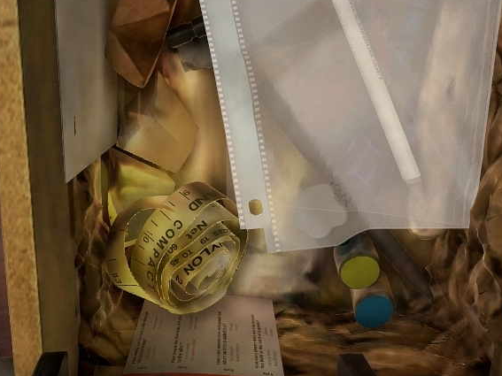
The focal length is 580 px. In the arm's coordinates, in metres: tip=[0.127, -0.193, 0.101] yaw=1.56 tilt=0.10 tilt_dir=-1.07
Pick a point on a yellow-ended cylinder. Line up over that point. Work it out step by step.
Yellow-ended cylinder: at (356, 275)
Spot straight below the gripper: (209, 245)
Gap right in the image ~ 0.069 m
Gap up in the image ~ -0.013 m
Image right, in the arm's axes = (cos(yaw), sin(yaw)) = (cos(1.56), sin(1.56)) = (0.011, 1.000)
Image up, in the arm's axes = (-sin(yaw), cos(yaw)) = (-1.000, 0.011)
Move = gap right * image right + gap up * image up = 0.069 * (0.011, 1.000) + (-0.013) * (-1.000, 0.011) = (0.014, 0.069) m
New position = tip + move = (0.127, -0.193) + (0.014, 0.069) = (0.141, -0.124) m
Distance to move = sqrt(0.014**2 + 0.069**2) = 0.070 m
Lined up already (within 0.02 m)? 0.070 >= 0.02, so no
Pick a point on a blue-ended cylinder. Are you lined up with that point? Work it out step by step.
Blue-ended cylinder: at (372, 297)
Spot straight below the gripper: (209, 245)
Gap right in the image ~ 0.077 m
Gap up in the image ~ -0.022 m
Image right, in the arm's axes = (cos(yaw), sin(yaw)) = (cos(1.56), sin(1.56)) = (0.011, 1.000)
Image up, in the arm's axes = (-sin(yaw), cos(yaw)) = (-1.000, 0.011)
Move = gap right * image right + gap up * image up = 0.077 * (0.011, 1.000) + (-0.022) * (-1.000, 0.011) = (0.023, 0.077) m
New position = tip + move = (0.127, -0.193) + (0.023, 0.077) = (0.150, -0.116) m
Distance to move = sqrt(0.023**2 + 0.077**2) = 0.080 m
Lined up (within 0.02 m)? 0.080 >= 0.02, so no
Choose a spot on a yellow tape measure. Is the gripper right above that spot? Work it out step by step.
Yellow tape measure: at (175, 257)
Spot straight below the gripper: (209, 245)
Gap right in the image ~ -0.014 m
Gap up in the image ~ 0.000 m
Image right, in the arm's axes = (cos(yaw), sin(yaw)) = (cos(1.56), sin(1.56)) = (0.011, 1.000)
Image up, in the arm's axes = (-sin(yaw), cos(yaw)) = (-1.000, 0.011)
Move = gap right * image right + gap up * image up = -0.014 * (0.011, 1.000) + 0.000 * (-1.000, 0.011) = (0.000, -0.014) m
New position = tip + move = (0.127, -0.193) + (0.000, -0.014) = (0.127, -0.207) m
Distance to move = sqrt(0.000**2 + (-0.014)**2) = 0.014 m
Lined up (within 0.02 m)? 0.014 < 0.02, so yes
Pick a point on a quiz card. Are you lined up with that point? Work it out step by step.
Quiz card: at (166, 363)
Spot straight below the gripper: (209, 245)
Gap right in the image ~ -0.016 m
Gap up in the image ~ -0.037 m
Image right, in the arm's axes = (cos(yaw), sin(yaw)) = (cos(1.56), sin(1.56)) = (0.011, 1.000)
Image up, in the arm's axes = (-sin(yaw), cos(yaw)) = (-1.000, 0.011)
Move = gap right * image right + gap up * image up = -0.016 * (0.011, 1.000) + (-0.037) * (-1.000, 0.011) = (0.037, -0.016) m
New position = tip + move = (0.127, -0.193) + (0.037, -0.016) = (0.164, -0.209) m
Distance to move = sqrt(0.037**2 + (-0.016)**2) = 0.040 m
Lined up (within 0.02 m)? 0.040 >= 0.02, so no
